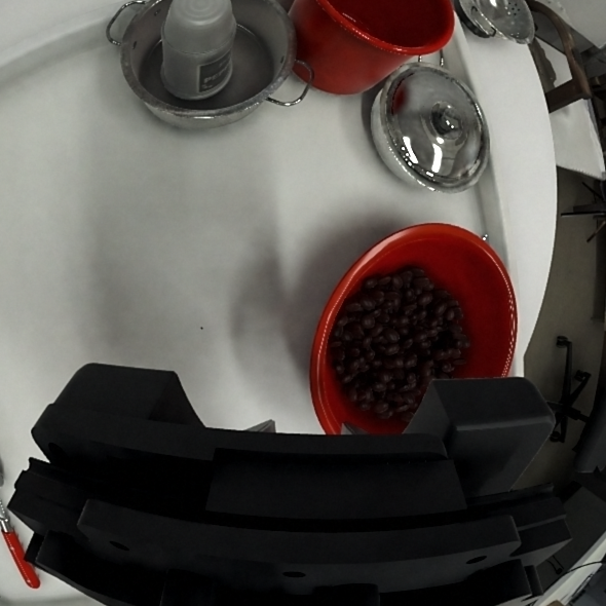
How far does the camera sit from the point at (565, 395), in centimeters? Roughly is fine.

~134 centimeters.

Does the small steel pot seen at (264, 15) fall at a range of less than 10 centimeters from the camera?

No.

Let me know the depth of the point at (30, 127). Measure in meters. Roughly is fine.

~0.15 meters.

